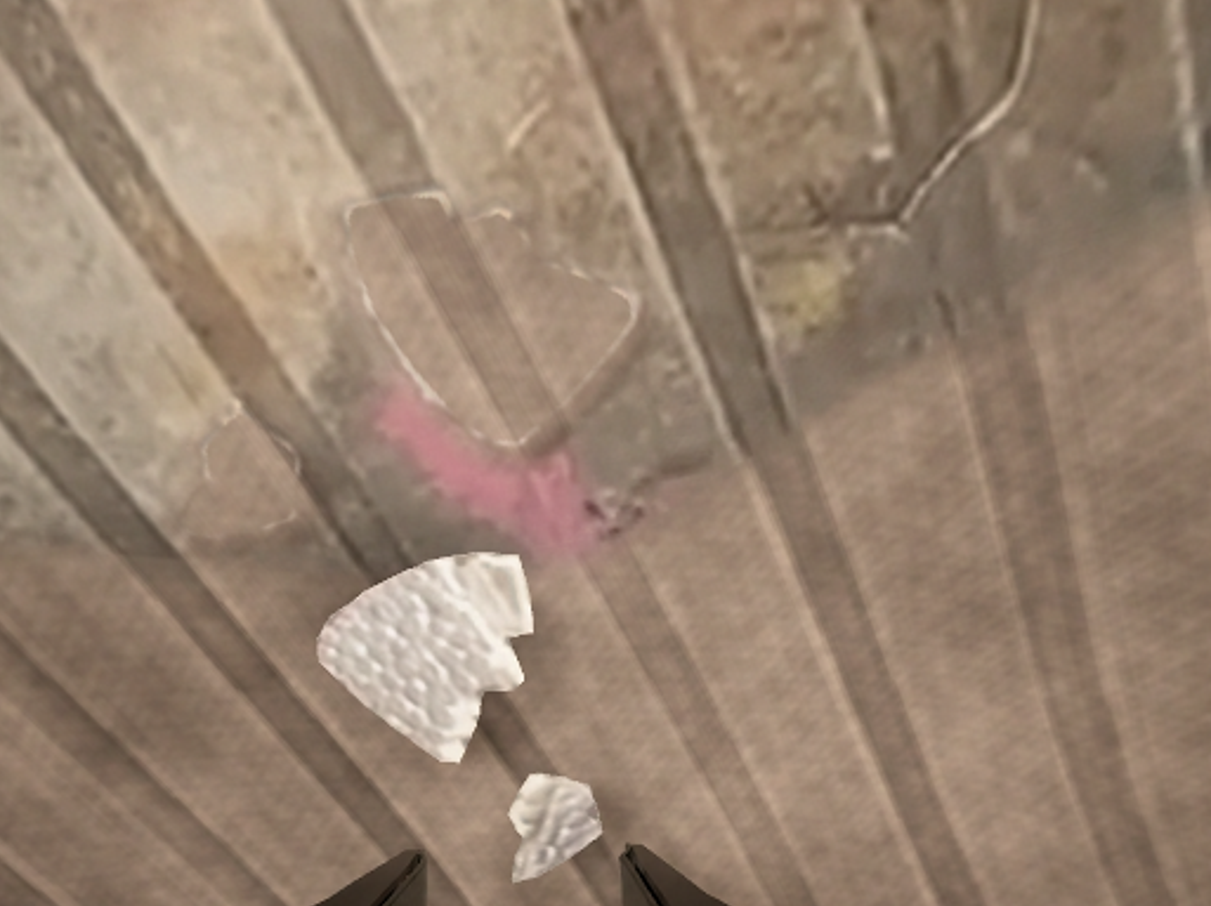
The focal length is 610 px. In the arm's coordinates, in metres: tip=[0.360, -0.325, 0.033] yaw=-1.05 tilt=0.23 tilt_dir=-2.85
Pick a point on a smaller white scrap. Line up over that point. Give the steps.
Smaller white scrap: at (546, 808)
Going straight down, the gripper lands at: (532, 844)
Gap right in the picture ≈ 0.003 m
Gap up in the picture ≈ 0.010 m
Picture right, in the arm's axes = (cos(yaw), sin(yaw)) = (cos(-1.05), sin(-1.05)) = (0.498, -0.867)
Picture up, in the arm's axes = (-sin(yaw), cos(yaw)) = (0.867, 0.498)
Move = gap right × picture right + gap up × picture up = 0.003 × (0.498, -0.867) + 0.010 × (0.867, 0.498) = (0.010, 0.002) m
Goal = tip + move = (0.360, -0.325) + (0.010, 0.002) = (0.370, -0.323) m
Distance to move = √(0.010² + 0.002²) = 0.010 m
Lined up before the move (within 0.02 m)? 0.010 < 0.02, so yes
